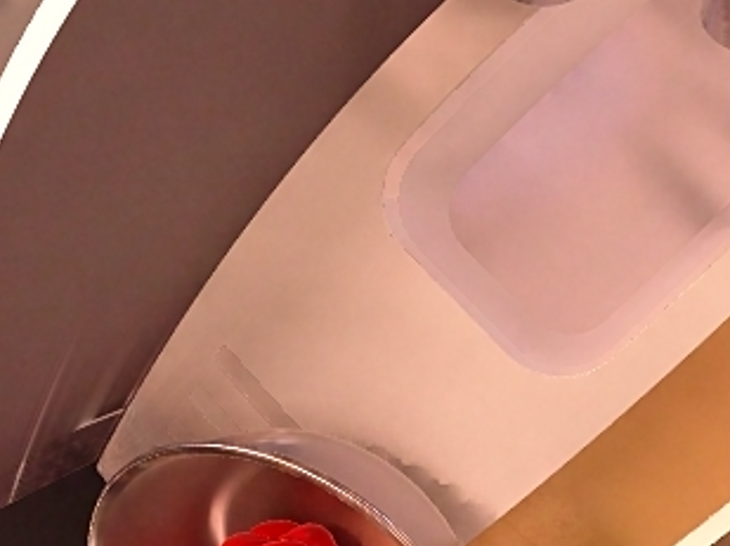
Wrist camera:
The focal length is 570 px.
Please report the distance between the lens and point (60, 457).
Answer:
Around 17.7 centimetres.
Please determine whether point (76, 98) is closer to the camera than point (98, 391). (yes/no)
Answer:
Yes.
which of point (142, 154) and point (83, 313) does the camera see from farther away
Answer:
Point (83, 313).
